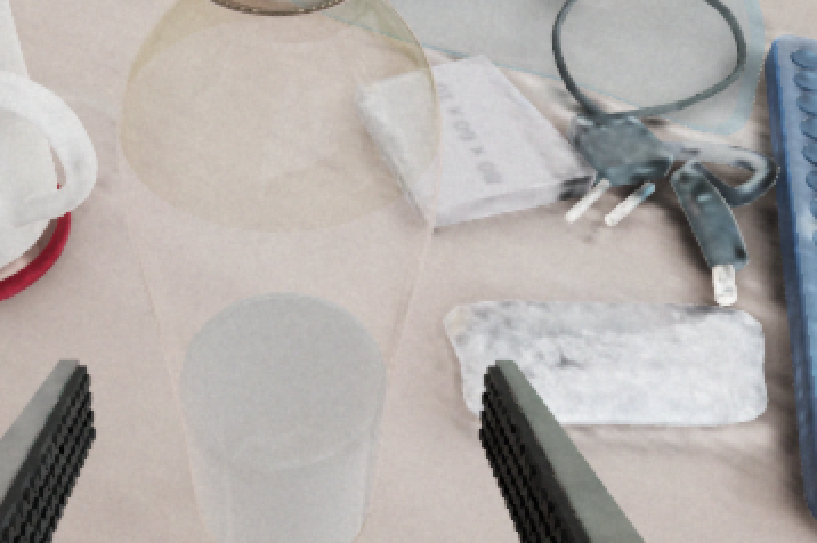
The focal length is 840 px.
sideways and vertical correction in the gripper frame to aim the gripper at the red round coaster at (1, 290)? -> left: 117 mm / down: 24 mm
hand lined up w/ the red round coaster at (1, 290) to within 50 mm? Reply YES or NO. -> NO
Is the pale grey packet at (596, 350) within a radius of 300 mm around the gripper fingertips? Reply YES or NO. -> YES
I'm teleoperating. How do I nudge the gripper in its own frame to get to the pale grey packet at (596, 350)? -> right: 117 mm / down: 37 mm / forward: 95 mm
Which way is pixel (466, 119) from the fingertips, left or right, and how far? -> right: 82 mm
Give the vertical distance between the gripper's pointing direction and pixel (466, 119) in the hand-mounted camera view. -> up: 33 mm
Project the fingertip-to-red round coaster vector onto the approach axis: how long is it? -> 125 mm
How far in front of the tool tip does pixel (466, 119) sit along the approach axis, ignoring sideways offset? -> 200 mm
